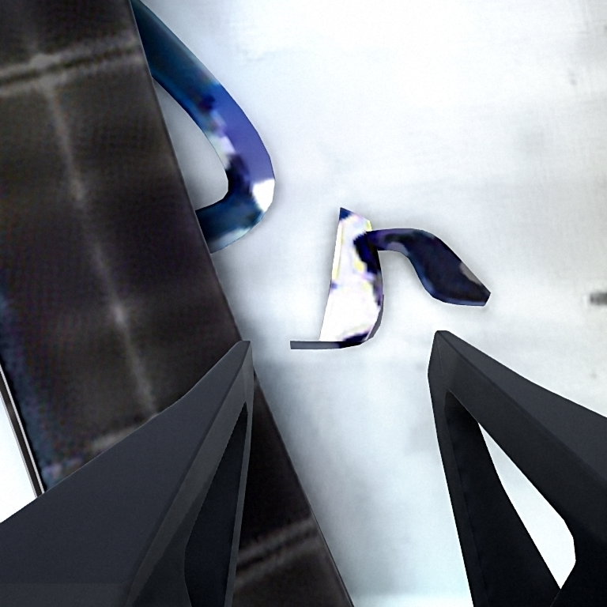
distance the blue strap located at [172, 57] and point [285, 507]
~6.0 inches

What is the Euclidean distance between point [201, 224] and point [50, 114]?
~2.1 inches

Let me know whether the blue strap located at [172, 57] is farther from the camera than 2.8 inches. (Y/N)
Y

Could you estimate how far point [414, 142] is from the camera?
~6.7 inches

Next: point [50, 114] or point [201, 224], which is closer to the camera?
point [50, 114]

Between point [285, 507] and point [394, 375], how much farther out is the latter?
~0.9 inches

